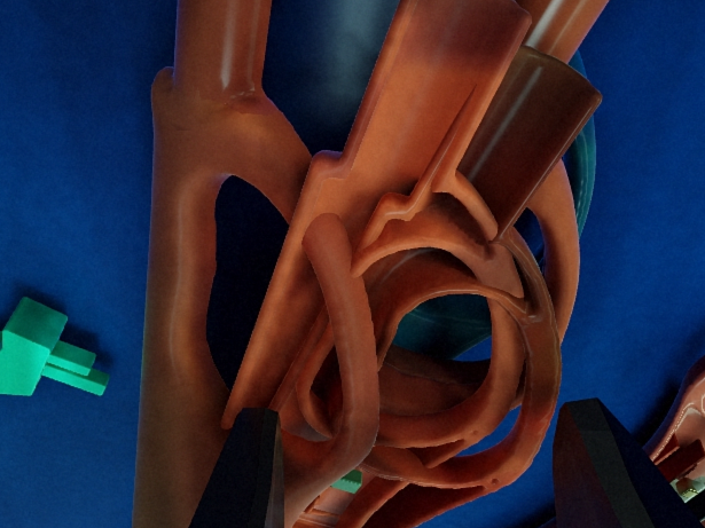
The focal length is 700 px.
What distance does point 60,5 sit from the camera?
3.98 inches

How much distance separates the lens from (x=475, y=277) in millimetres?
84

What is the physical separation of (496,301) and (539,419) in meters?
0.023

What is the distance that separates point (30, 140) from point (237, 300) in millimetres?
47

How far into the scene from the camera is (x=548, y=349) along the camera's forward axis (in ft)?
0.293

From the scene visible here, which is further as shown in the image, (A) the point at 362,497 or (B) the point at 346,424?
(A) the point at 362,497

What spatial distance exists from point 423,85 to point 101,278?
8.8 centimetres

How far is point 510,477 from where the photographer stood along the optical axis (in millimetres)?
108

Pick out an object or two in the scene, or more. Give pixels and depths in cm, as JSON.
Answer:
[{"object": "orange shell", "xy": [472, 368], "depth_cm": 11.8}]

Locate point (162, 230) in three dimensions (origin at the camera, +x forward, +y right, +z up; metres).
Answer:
(0.091, -0.025, 0.004)

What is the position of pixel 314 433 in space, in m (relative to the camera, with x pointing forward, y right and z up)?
(0.113, -0.006, -0.027)

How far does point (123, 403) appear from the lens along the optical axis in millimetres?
161

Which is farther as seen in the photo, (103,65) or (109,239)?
(109,239)

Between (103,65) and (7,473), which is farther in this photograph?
(7,473)

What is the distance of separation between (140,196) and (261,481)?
65 mm

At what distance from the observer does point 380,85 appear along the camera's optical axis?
65 mm

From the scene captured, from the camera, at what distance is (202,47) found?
0.248 ft

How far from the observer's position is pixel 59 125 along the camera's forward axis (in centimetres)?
11.4
